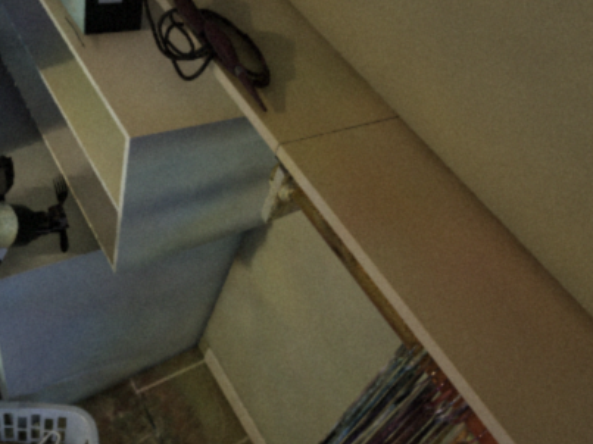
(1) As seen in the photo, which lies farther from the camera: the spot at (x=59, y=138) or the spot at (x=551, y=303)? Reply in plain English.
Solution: Of the spot at (x=59, y=138) and the spot at (x=551, y=303), the more remote from the camera is the spot at (x=59, y=138).
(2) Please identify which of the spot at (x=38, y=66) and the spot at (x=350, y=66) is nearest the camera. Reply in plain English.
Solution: Looking at the spot at (x=38, y=66) and the spot at (x=350, y=66), what sits nearer the lens is the spot at (x=350, y=66).
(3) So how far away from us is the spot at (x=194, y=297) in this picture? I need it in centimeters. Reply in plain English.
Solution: The spot at (x=194, y=297) appears at a camera distance of 155.3 centimetres.
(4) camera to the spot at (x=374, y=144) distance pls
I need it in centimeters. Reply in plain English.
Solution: Seen from the camera, the spot at (x=374, y=144) lies at a depth of 81.1 centimetres.
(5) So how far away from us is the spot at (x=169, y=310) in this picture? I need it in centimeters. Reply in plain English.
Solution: The spot at (x=169, y=310) has a depth from the camera of 152.1 centimetres.
